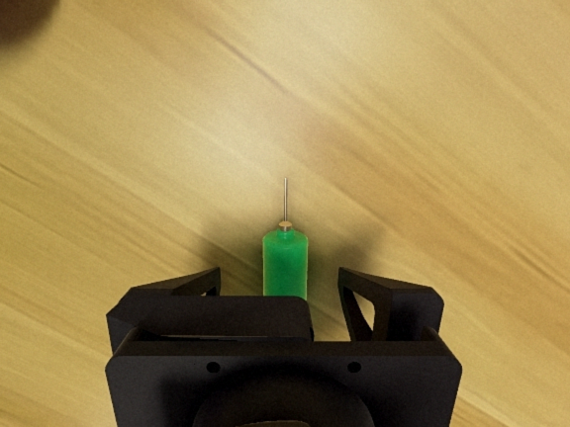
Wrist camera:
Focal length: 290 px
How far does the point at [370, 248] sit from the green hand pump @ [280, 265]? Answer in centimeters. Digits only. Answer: 7.1
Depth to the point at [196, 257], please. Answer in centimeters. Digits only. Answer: 20.8
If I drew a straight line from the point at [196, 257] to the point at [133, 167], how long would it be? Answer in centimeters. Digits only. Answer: 7.4
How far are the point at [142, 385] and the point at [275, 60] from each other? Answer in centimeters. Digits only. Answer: 16.8
